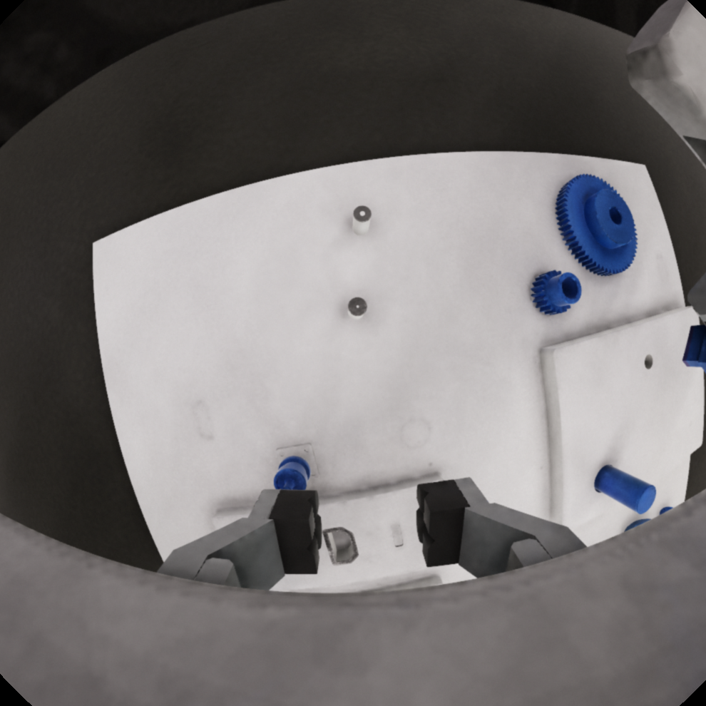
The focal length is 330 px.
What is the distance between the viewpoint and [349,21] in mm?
154

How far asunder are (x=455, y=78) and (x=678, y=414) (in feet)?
0.875

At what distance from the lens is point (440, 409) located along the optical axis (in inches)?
5.98

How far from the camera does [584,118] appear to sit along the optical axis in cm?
15.8

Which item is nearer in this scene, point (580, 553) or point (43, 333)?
point (580, 553)

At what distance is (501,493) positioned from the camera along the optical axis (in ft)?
0.503

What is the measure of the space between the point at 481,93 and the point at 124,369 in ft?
0.885

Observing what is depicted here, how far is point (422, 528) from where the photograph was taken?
7.9 cm

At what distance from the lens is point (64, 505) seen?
0.506 ft

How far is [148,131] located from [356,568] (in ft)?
0.936

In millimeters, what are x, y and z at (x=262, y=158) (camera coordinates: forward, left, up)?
(154, 49, 105)

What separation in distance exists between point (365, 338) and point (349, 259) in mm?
38

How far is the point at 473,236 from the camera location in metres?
0.151

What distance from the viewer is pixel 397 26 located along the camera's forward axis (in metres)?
0.154

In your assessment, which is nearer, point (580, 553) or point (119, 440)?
point (580, 553)

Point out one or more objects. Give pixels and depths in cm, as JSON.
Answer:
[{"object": "blue peg", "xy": [623, 493], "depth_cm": 11.7}, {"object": "small blue gear", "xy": [565, 288], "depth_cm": 14.2}, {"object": "big blue round gear", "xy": [588, 197], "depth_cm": 14.2}]

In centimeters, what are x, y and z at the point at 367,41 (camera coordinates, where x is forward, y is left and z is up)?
(15.4, -0.9, 21.0)
